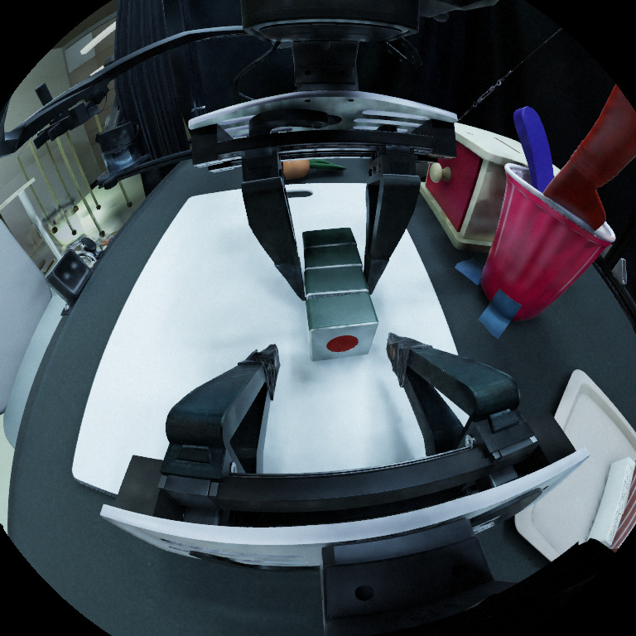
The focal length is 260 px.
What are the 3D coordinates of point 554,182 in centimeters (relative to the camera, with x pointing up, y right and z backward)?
(7.0, 12.3, -8.2)

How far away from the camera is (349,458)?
0.126m

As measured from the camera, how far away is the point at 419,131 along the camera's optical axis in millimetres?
126

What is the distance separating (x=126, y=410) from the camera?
5.46 inches

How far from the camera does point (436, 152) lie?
0.116m

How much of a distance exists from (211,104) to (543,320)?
844mm

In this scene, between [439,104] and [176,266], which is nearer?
[176,266]

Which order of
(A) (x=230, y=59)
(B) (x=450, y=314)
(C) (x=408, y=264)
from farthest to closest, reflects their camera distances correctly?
(A) (x=230, y=59), (C) (x=408, y=264), (B) (x=450, y=314)

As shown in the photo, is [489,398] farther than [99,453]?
No

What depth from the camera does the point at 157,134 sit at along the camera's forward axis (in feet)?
1.551

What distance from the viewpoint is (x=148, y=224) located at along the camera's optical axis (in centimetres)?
29.6

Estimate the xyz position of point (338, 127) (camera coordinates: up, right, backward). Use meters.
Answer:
(0.122, 0.013, -0.137)

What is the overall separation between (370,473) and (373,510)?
2.5cm

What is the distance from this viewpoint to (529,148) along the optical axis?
0.404ft

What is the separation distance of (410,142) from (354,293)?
0.307 feet

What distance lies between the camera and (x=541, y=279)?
0.134 meters

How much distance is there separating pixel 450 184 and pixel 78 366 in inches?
16.57
